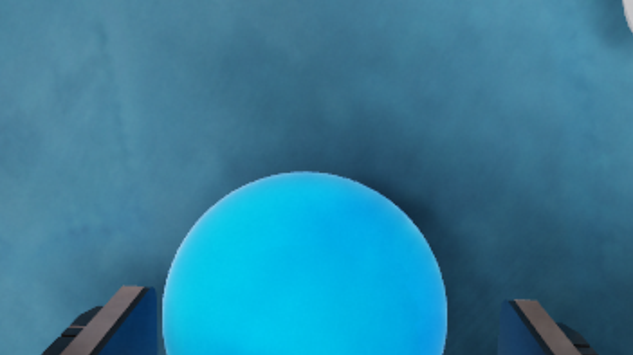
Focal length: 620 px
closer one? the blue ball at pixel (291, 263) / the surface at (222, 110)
the blue ball at pixel (291, 263)
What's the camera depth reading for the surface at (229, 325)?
11.5 cm
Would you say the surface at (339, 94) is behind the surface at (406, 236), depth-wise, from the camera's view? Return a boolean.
true
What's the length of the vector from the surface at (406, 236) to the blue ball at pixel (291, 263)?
2.7 cm
